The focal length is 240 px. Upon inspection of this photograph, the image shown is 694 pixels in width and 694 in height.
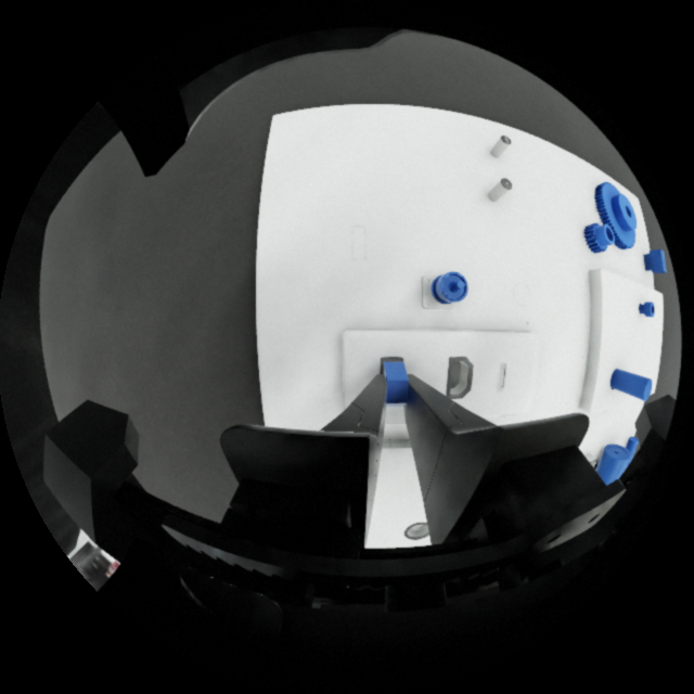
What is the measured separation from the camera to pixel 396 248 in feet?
0.394

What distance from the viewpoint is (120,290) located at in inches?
5.70

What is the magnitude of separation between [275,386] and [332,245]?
0.086m

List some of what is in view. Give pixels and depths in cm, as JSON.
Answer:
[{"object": "small blue block", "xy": [401, 380], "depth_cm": 9.5}, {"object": "blue peg", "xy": [617, 384], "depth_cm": 9.5}]

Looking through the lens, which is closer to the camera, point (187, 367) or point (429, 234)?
point (429, 234)

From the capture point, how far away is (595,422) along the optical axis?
121mm

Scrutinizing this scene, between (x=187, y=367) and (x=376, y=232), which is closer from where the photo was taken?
(x=376, y=232)

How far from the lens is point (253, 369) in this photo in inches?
5.58

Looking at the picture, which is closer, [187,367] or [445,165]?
[445,165]

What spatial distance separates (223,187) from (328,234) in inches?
3.60

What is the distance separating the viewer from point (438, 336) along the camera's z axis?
116mm

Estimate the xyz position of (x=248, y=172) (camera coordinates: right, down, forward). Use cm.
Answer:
(-6.7, -11.9, 12.5)

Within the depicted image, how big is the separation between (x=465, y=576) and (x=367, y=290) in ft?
0.401

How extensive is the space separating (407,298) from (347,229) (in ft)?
0.163

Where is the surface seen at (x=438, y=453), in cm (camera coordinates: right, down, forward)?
(2.7, 3.1, 6.2)

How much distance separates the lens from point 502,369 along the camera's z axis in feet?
0.381

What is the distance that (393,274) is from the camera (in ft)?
0.401

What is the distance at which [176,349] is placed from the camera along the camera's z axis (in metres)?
0.146
